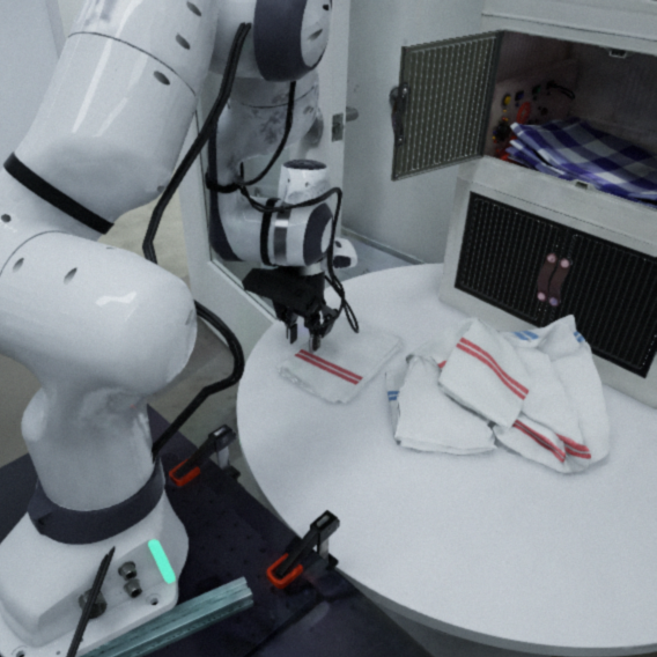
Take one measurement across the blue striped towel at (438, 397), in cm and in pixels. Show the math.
True span ≈ 15.3 cm
Edge pixels: (433, 361), (446, 453)
Apparent span = √((446 - 433)² + (453 - 361)²) = 93 px
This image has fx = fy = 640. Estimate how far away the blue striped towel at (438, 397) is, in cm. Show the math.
Distance from the camera = focal length × true span / apparent span = 640 × 15.3 / 93 = 105.3 cm
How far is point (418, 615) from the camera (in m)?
0.80
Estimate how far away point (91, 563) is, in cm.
60.8
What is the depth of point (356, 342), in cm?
122.0
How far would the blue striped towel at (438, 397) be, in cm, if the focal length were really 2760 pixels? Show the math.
Distance from the camera = focal length × true span / apparent span = 2760 × 15.3 / 93 = 454.1 cm
